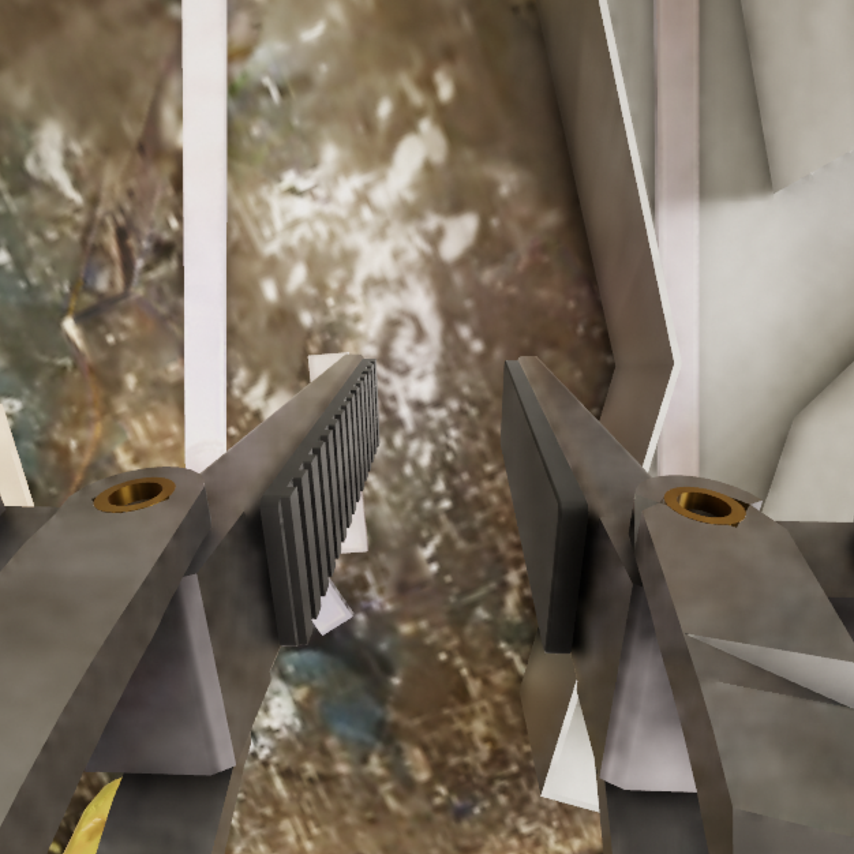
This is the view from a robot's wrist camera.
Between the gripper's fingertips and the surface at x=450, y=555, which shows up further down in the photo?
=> the surface at x=450, y=555
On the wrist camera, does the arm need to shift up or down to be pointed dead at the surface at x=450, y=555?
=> down
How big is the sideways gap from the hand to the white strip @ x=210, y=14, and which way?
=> 87 mm left
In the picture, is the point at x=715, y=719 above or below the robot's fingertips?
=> below
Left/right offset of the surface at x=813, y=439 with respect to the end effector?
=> 131 mm right
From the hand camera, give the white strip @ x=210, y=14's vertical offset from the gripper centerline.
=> 110 mm up
